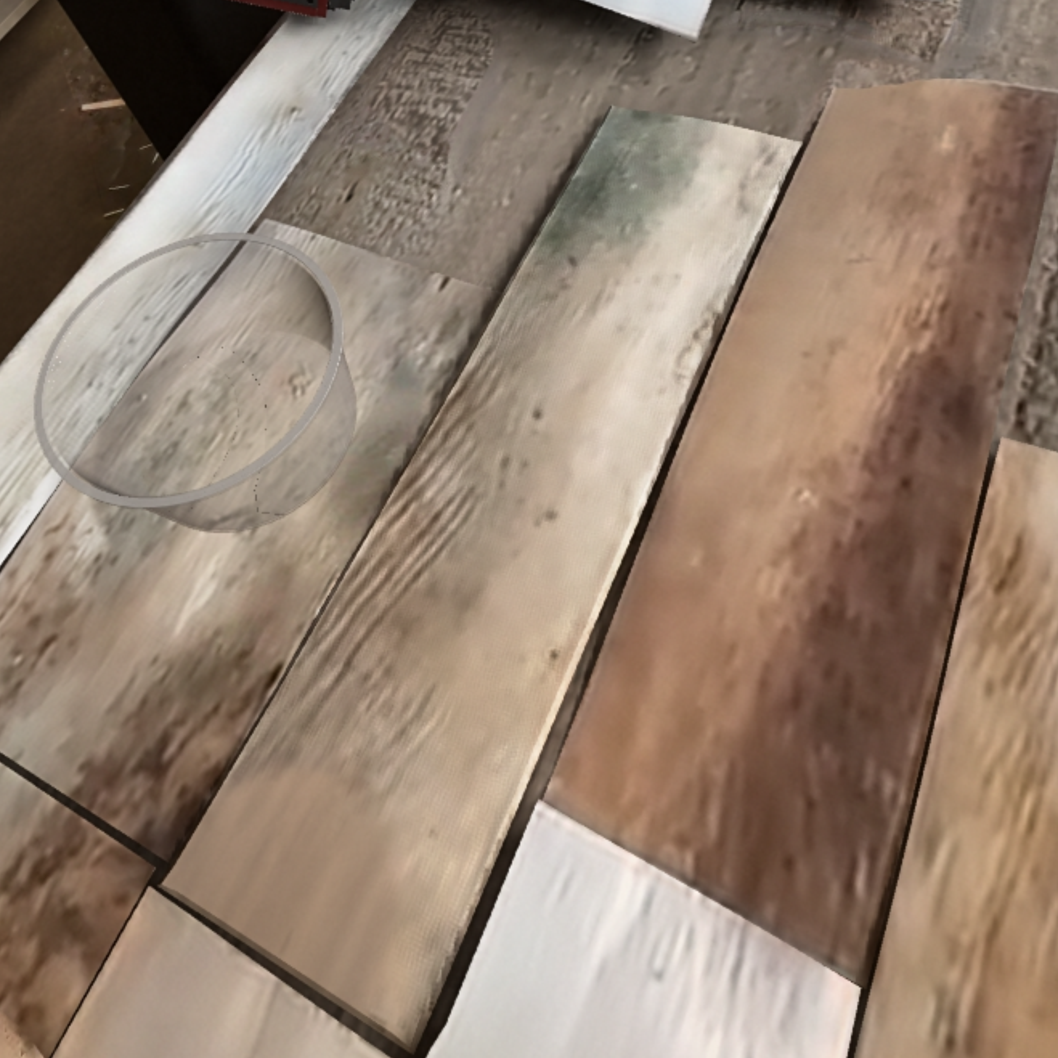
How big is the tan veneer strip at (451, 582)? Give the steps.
Actual span ≈ 40.5 cm
Edge pixels: (285, 970), (653, 112)
Apparent span = sqrt((653 - 285)^2 + (970 - 112)^2) = 934 px
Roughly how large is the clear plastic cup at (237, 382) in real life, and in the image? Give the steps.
Actual span ≈ 12.7 cm
Edge pixels: (36, 382), (353, 382)
Apparent span = 353 - 36 = 317 px
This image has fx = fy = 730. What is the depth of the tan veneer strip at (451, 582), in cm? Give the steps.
Distance = focal length * actual span / apparent span = 730 * 40.5 / 934 = 31.7 cm
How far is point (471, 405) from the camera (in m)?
0.318
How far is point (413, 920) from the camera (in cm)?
24.1
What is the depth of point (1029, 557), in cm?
25.5
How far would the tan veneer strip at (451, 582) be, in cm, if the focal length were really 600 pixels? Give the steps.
Distance = focal length * actual span / apparent span = 600 * 40.5 / 934 = 26.0 cm
